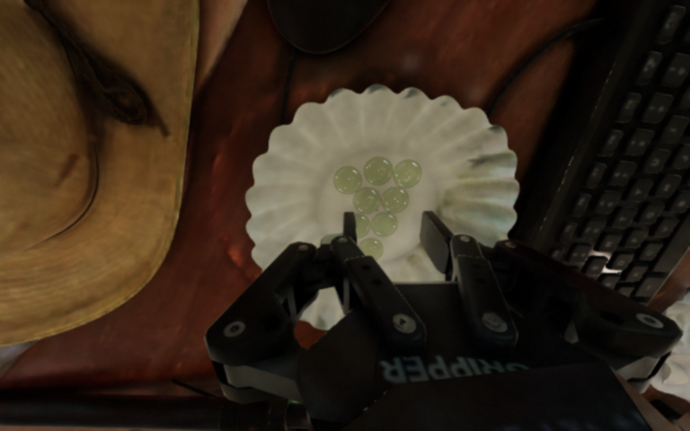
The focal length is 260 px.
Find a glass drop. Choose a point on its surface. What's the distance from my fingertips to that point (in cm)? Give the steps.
Where the fingertips would meet: at (387, 223), depth ≈ 17.2 cm
Glass drop: at (367, 205), depth ≈ 17.6 cm
Ahead = object depth − fingertip depth = 17.6 − 17.2 = 0.4 cm
Right of the fingertips ≈ -1.2 cm
Down from the fingertips ≈ -1.3 cm
Straight-line distance = √(ahead² + right² + down²) = √(0.4² + (-1.2)² + (-1.3)²) = 1.8 cm
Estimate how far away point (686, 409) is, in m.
0.29
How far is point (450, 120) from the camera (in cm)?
13.7
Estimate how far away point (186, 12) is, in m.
0.13
